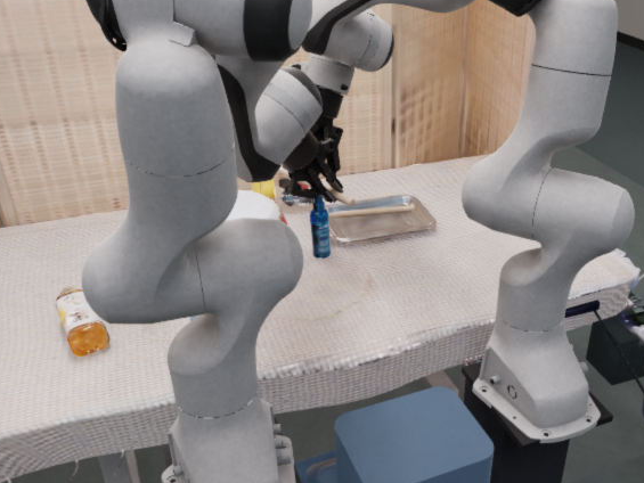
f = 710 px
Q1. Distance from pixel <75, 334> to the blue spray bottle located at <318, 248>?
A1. It's about 51.5cm.

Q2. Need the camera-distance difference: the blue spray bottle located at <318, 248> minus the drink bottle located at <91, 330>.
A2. by 26.2cm

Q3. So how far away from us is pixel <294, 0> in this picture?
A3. Around 67.5cm.

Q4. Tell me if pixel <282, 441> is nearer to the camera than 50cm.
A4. no

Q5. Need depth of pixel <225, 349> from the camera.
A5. Its depth is about 89.4cm.

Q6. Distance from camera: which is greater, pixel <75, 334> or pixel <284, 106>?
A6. Farther: pixel <75, 334>

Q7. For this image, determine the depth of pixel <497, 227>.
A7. Close to 102.4cm.

